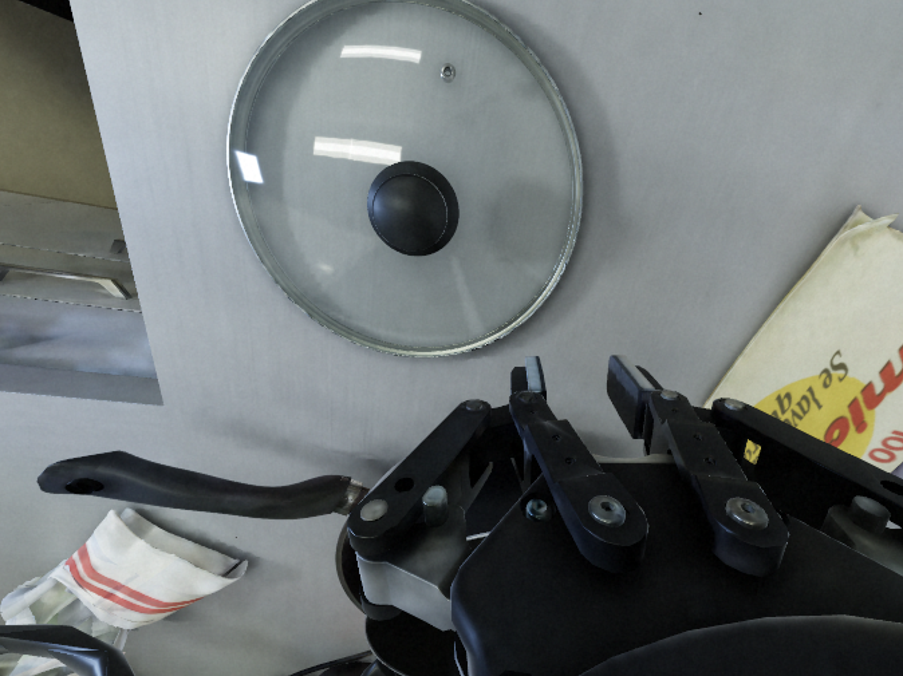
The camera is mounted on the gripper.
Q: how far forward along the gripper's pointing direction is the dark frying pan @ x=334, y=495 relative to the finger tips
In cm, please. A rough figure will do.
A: 8 centimeters forward.
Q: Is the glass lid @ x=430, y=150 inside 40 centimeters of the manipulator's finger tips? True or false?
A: True.
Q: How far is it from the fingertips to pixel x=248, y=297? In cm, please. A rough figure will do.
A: It measures 26 centimeters.
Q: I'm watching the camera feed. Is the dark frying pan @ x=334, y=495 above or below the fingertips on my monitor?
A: The dark frying pan @ x=334, y=495 appears below the fingertips in the photo.
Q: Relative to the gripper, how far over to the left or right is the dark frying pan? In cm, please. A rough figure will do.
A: Roughly 18 centimeters to the left.
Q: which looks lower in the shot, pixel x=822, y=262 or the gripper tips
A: In the shot, the gripper tips appear lower than pixel x=822, y=262.
